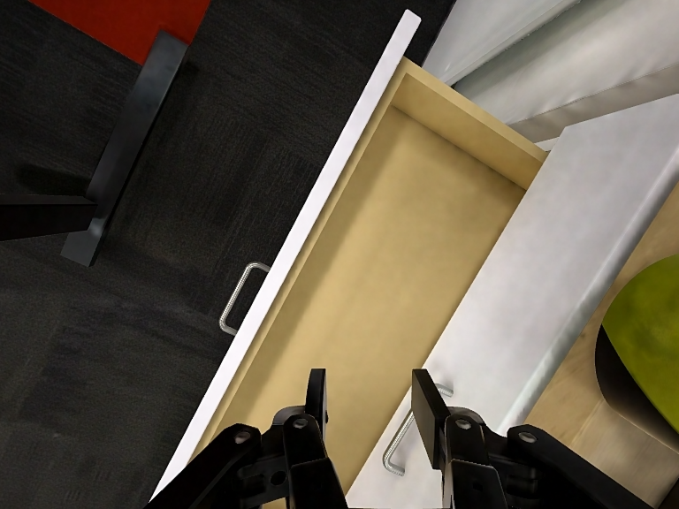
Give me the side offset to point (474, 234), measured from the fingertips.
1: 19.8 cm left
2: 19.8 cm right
2
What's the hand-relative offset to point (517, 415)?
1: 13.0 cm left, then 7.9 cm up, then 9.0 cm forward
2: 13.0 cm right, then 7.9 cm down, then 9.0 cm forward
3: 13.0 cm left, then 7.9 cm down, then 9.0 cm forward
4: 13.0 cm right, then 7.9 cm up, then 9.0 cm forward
2
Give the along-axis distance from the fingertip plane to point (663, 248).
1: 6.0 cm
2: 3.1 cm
1
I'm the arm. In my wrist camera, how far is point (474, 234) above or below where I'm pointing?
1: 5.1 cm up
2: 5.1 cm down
1
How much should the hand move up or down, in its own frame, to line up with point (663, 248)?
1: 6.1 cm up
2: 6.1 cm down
1
